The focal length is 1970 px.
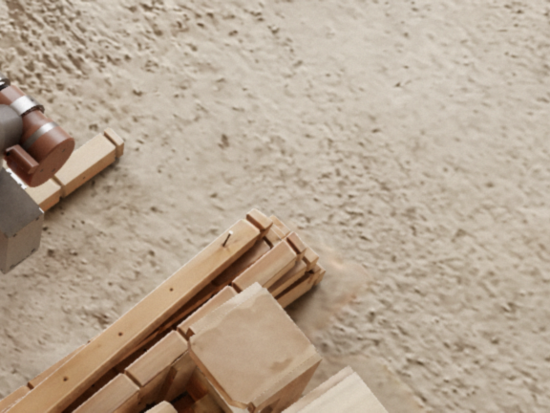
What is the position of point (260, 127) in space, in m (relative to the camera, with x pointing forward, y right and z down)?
(2.100, -0.016, -0.084)

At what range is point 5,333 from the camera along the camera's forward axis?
1949 millimetres

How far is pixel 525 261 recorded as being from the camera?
2.08 m

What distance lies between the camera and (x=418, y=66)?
7.109 ft

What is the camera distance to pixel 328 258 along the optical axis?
6.708 ft

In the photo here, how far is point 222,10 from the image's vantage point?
2156mm

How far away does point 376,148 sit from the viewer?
83.15 inches

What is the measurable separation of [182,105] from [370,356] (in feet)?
1.11

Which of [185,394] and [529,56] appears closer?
[185,394]

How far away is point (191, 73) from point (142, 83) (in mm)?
55

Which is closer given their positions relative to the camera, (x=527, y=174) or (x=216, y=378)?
(x=216, y=378)

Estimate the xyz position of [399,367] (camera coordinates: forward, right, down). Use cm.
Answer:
(200.3, 12.7, 16.4)

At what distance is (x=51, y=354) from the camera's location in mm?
1947

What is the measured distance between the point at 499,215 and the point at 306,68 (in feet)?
0.86

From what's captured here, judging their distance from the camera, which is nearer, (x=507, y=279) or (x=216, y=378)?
(x=216, y=378)

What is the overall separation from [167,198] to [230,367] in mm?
315

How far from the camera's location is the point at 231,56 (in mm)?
2133

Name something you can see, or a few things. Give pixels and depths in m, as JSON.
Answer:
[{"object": "wooden bar", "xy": [131, 326], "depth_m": 1.858}]
